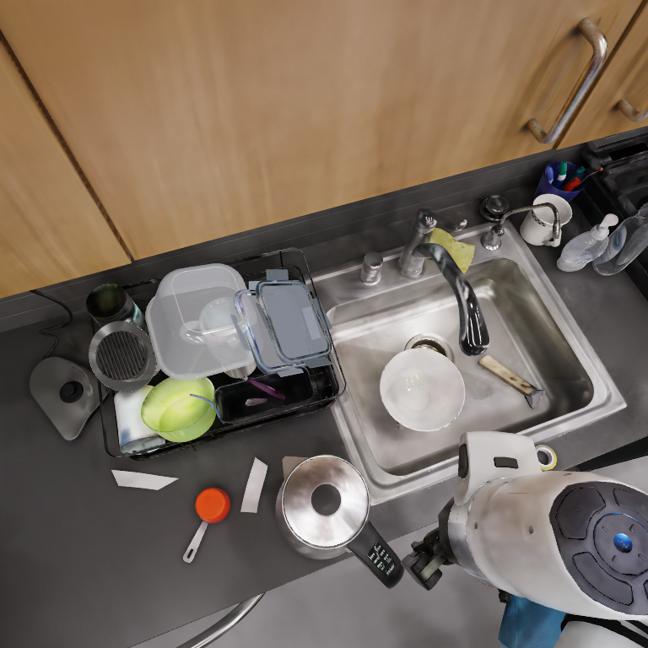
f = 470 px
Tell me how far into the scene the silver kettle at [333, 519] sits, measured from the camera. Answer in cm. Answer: 60.9
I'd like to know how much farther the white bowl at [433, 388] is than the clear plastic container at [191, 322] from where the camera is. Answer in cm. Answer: 34.7
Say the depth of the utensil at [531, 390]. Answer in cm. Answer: 105.5
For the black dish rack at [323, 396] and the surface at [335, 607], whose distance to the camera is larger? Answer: surface at [335, 607]
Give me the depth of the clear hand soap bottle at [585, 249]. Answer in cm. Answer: 97.6
